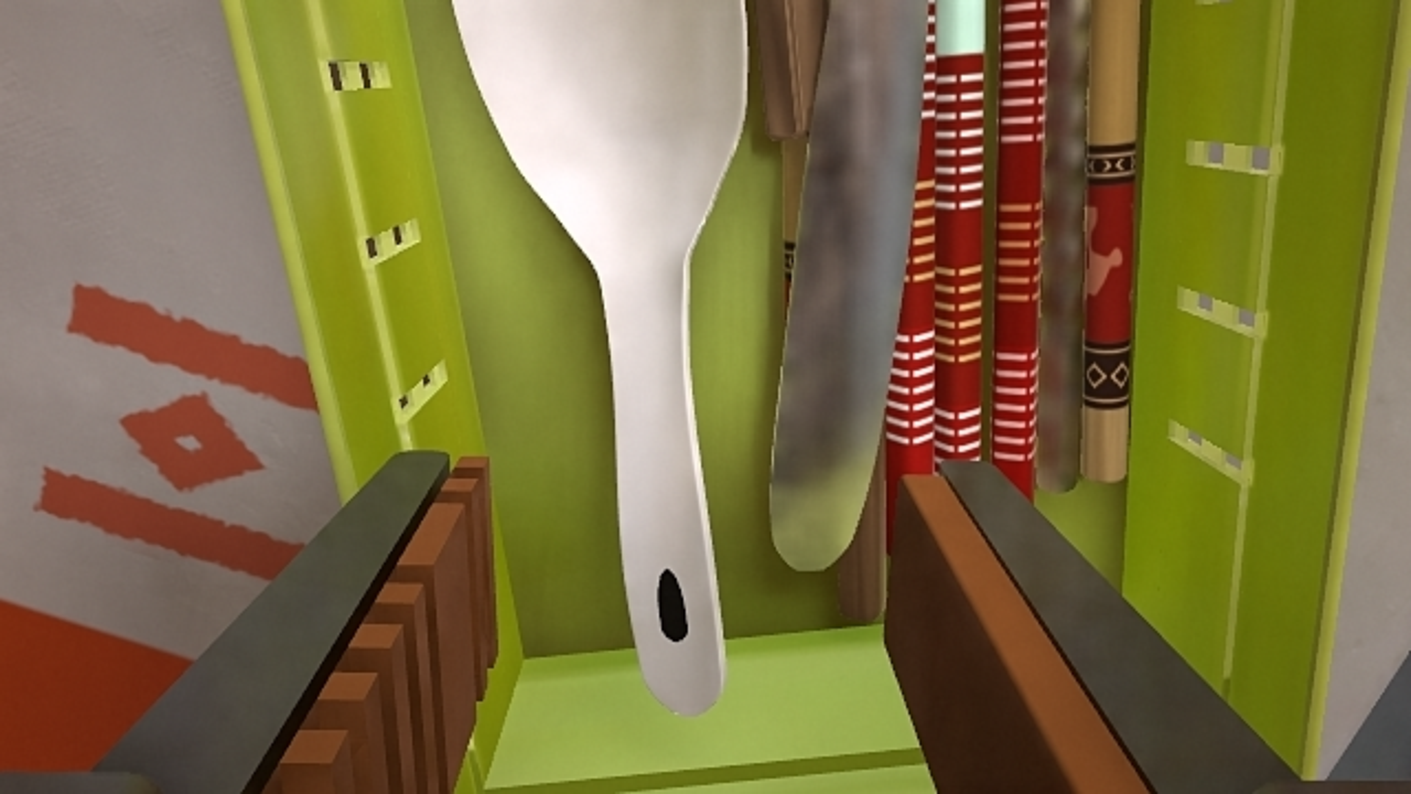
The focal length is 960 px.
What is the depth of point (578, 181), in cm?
13.4
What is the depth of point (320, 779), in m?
0.037
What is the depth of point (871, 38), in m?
0.117
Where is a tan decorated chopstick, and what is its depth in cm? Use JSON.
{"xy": [1121, 71], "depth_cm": 13.0}
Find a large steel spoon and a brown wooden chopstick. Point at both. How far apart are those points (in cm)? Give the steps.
Large steel spoon: pixel (860, 320), depth ≈ 13.2 cm
Brown wooden chopstick: pixel (871, 556), depth ≈ 15.1 cm
Gap across the image ≈ 3.6 cm
Depth gap = 15.1 - 13.2 = 1.9 cm
Total distance = √(gap across the image² + depth gap²) = √(3.6² + 1.9²) = 4.1 cm
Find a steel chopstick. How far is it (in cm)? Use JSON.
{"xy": [1061, 347], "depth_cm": 14.3}
